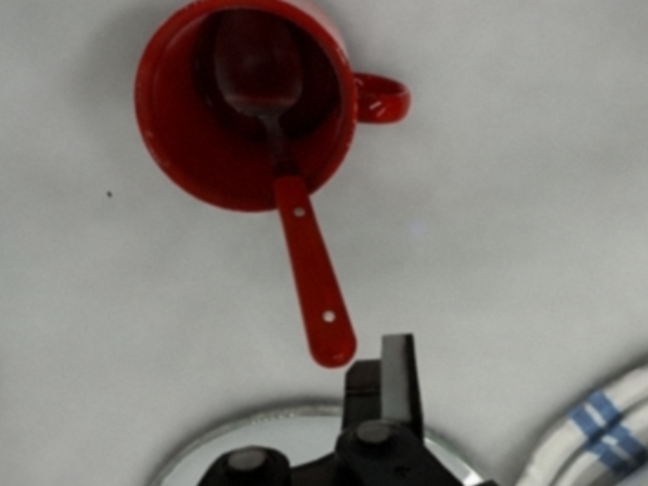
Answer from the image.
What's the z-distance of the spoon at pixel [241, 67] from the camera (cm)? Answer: 37.3 cm.
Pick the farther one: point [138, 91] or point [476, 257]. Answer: Point [476, 257].
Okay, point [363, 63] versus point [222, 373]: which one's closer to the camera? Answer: Point [363, 63].
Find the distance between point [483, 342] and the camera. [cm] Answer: 45.2 cm.
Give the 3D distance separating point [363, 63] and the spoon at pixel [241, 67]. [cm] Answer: 6.2 cm.
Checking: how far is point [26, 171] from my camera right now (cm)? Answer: 42.3 cm.
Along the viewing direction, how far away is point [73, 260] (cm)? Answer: 44.4 cm.
